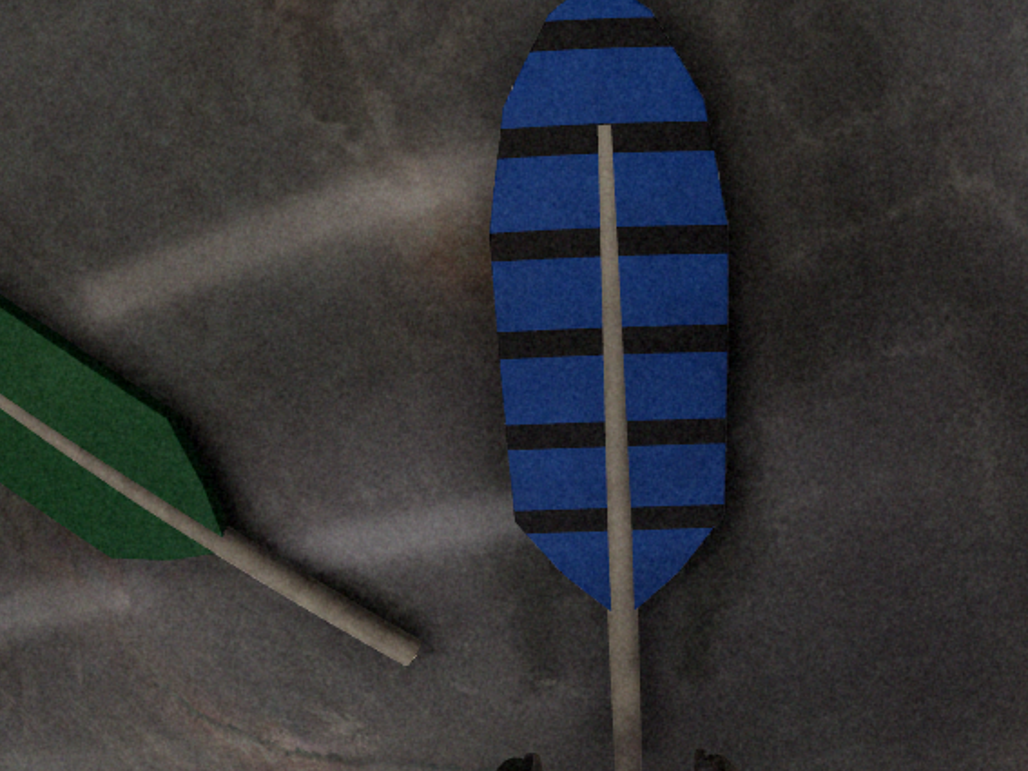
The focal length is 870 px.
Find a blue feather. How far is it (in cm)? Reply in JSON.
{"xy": [635, 247], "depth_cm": 11.3}
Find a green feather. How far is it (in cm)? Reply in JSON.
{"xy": [133, 452], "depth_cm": 12.7}
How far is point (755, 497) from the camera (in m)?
0.136
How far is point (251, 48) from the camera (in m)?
0.102
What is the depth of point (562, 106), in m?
0.104
